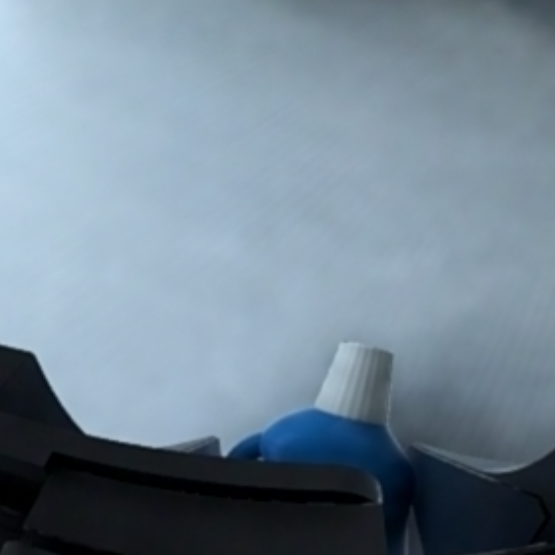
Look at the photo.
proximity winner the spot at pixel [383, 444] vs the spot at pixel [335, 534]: The spot at pixel [335, 534].
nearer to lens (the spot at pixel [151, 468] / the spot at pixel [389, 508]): The spot at pixel [151, 468].
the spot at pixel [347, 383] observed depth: 144 mm.
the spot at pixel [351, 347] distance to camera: 149 mm.
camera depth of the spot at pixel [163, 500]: 38 mm.
